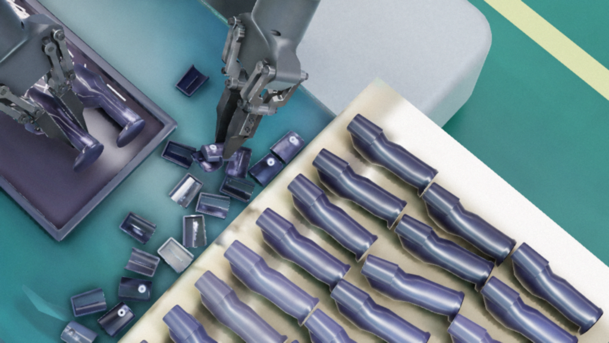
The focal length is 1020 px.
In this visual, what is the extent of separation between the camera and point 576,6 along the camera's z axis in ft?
6.240

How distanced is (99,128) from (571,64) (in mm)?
1132

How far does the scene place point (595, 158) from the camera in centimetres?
180.6

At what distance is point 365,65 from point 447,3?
0.560 feet

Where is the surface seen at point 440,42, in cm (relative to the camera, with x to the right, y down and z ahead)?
(21.2, -20.1, 159.8)

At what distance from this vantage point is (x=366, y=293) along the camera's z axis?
2.889ft

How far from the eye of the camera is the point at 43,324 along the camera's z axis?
2.998 ft

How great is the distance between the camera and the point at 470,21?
5.281 ft

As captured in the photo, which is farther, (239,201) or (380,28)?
(380,28)

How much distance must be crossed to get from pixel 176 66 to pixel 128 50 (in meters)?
0.050

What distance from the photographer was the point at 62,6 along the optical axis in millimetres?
1016

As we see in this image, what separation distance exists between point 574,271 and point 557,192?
0.882 meters

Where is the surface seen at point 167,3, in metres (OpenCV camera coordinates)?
(-0.136, -0.167, 1.018)

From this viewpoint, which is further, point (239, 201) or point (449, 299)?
point (239, 201)

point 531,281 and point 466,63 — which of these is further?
point 466,63

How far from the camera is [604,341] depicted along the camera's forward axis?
0.907 metres

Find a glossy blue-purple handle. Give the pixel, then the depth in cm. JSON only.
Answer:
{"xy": [254, 265], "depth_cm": 88.8}

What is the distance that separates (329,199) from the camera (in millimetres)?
949
